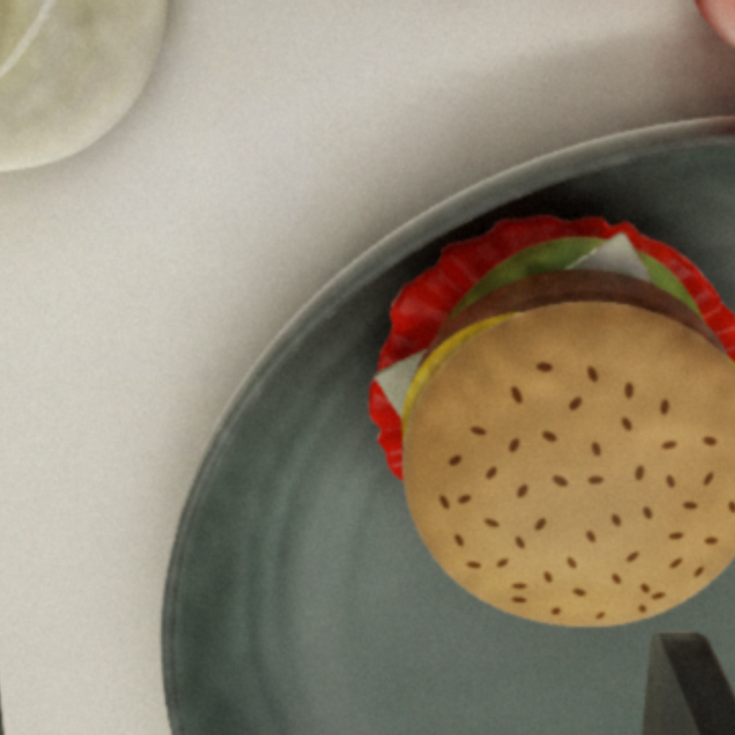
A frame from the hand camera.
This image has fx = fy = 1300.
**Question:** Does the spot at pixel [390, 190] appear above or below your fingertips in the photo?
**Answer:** Above.

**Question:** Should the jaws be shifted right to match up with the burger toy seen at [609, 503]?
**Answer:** Yes.

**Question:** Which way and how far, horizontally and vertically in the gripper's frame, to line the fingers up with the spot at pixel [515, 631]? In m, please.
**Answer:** Right: 0.045 m, down: 0.069 m.

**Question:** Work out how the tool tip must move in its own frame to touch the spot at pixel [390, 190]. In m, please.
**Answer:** Right: 0.014 m, up: 0.039 m, forward: 0.119 m.

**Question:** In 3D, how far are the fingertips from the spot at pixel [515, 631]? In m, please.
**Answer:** 0.142 m.

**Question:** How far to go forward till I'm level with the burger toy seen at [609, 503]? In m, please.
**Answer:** 0.047 m.

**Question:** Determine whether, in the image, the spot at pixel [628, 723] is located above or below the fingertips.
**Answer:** Below.

